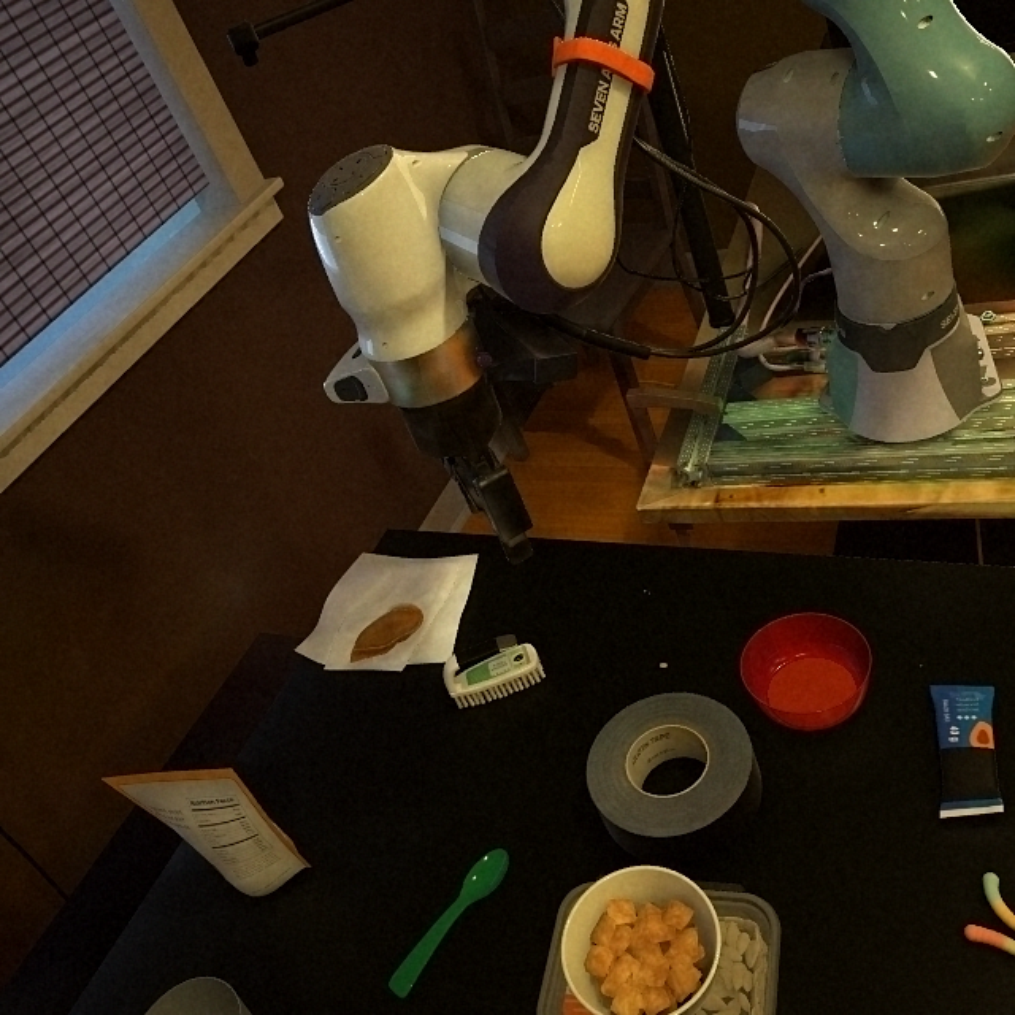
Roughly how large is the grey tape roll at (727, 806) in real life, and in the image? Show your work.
True span ~ 16.0 cm
Opposite edges: (637, 701), (715, 856)
Apparent span = sqrt((715 - 637)**2 + (856 - 701)**2) = 174 px
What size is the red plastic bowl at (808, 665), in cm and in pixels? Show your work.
True span ~ 12.2 cm
Opposite edges: (740, 661), (868, 680)
Apparent span = sqrt((868 - 740)**2 + (680 - 661)**2) = 129 px
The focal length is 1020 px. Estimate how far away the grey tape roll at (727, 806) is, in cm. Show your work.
Distance from the camera = focal length * true span / apparent span = 1020 * 16.0 / 174 = 93.8 cm
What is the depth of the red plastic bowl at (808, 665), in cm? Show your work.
Distance from the camera = focal length * true span / apparent span = 1020 * 12.2 / 129 = 96.5 cm
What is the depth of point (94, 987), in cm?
102.4
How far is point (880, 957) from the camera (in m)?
0.797
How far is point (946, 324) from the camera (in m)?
1.014
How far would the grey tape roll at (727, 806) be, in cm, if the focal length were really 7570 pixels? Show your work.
Distance from the camera = focal length * true span / apparent span = 7570 * 16.0 / 174 = 696.1 cm
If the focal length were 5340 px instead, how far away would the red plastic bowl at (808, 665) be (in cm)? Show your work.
Distance from the camera = focal length * true span / apparent span = 5340 * 12.2 / 129 = 505.0 cm
